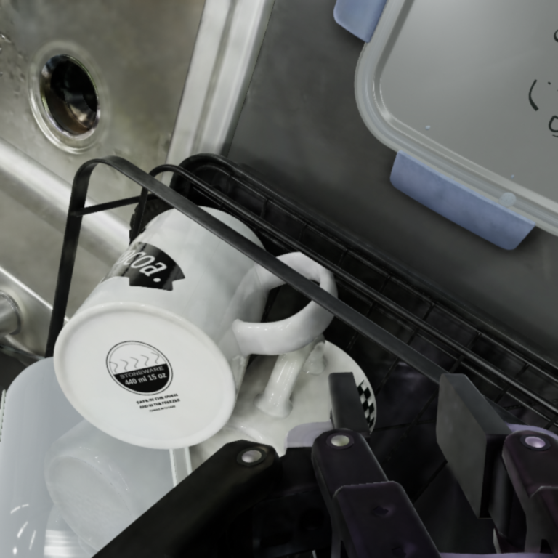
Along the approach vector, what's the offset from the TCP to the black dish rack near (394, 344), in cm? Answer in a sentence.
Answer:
To be level with the black dish rack near (394, 344), the gripper must still advance 6.8cm.
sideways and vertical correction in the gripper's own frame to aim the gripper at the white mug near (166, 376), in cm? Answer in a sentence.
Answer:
The in-plane displacement from the gripper axis to the white mug near (166, 376) amounts to 8.5cm left and 2.9cm down.
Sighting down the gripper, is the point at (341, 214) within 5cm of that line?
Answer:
yes
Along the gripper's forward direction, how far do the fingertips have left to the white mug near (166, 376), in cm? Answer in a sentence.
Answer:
For the fingertips to be even with the white mug near (166, 376), the arm must advance 8.7cm.
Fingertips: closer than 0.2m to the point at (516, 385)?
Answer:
yes
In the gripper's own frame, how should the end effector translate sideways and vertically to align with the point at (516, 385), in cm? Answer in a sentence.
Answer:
In the gripper's frame, pointing the fingers straight at the point at (516, 385) calls for a shift of 7.2cm right and 3.2cm down.
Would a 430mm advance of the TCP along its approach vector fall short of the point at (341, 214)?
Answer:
no
